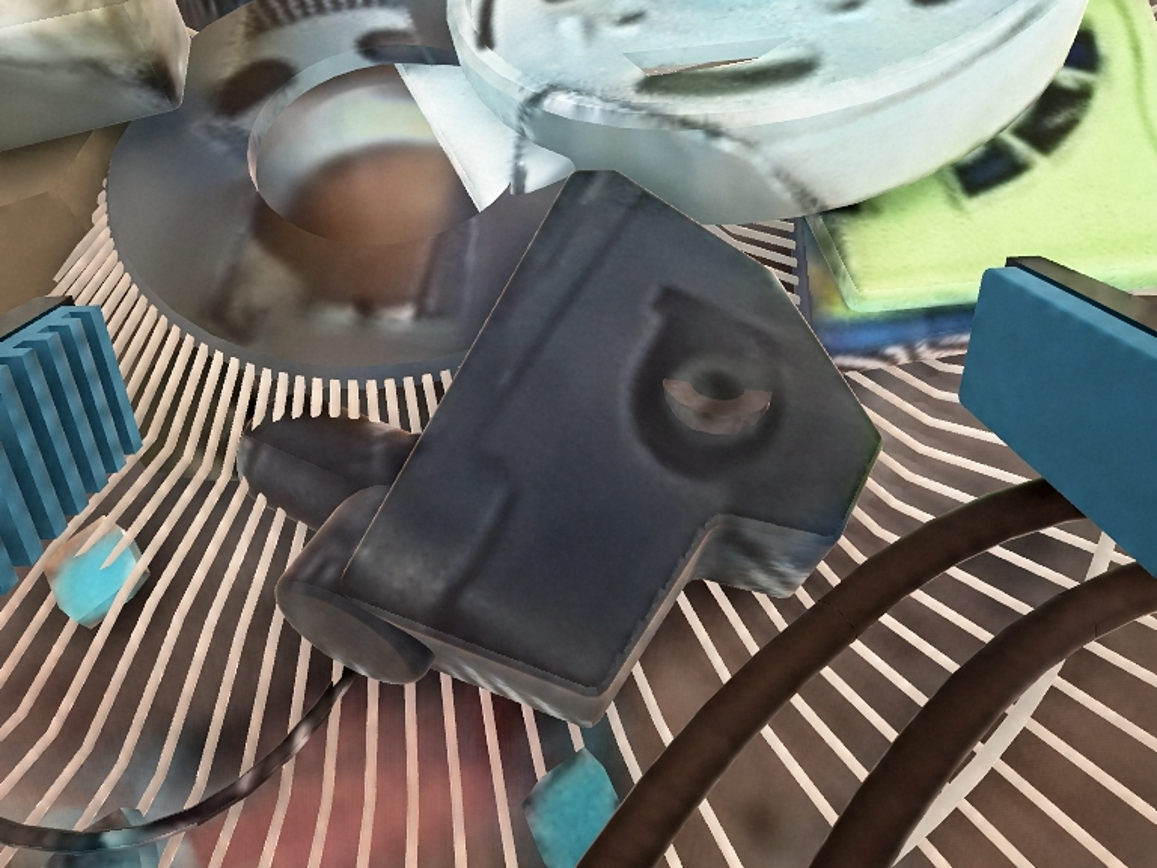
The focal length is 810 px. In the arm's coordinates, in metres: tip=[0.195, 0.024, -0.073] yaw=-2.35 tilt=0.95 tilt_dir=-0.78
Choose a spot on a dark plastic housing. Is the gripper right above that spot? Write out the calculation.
Dark plastic housing: pixel (559, 430)
Going straight down, the gripper lands at: (555, 432)
Offset right in the image ≈ 0.001 m
Offset up in the image ≈ -0.001 m
Image right, in the arm's axes = (cos(yaw), sin(yaw)) = (cos(-2.35), sin(-2.35)) = (-0.703, -0.711)
Image up, in the arm's axes = (-sin(yaw), cos(yaw)) = (0.711, -0.703)
Move = offset right * image right + offset up * image up = 0.001 * (-0.703, -0.711) + (-0.001) * (0.711, -0.703) = (-0.001, 0.000) m
Goal = tip + move = (0.195, 0.024) + (-0.001, 0.000) = (0.194, 0.024) m
Length of the move = sqrt((-0.001)^2 + 0.000^2) = 0.001 m
Lined up (within 0.02 m)? 0.001 < 0.02, so yes
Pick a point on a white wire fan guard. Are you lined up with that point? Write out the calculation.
White wire fan guard: pixel (186, 186)
Going straight down, the gripper lands at: (555, 432)
Offset right in the image ≈ -0.057 m
Offset up in the image ≈ 0.049 m
Image right, in the arm's axes = (cos(yaw), sin(yaw)) = (cos(-2.35), sin(-2.35)) = (-0.703, -0.711)
Image up, in the arm's axes = (-sin(yaw), cos(yaw)) = (0.711, -0.703)
Move = offset right * image right + offset up * image up = -0.057 * (-0.703, -0.711) + 0.049 * (0.711, -0.703) = (0.075, 0.006) m
Goal = tip + move = (0.195, 0.024) + (0.075, 0.006) = (0.270, 0.030) m
Length of the move = sqrt(0.075^2 + 0.006^2) = 0.075 m
Lined up (within 0.02 m)? 0.075 >= 0.02, so no
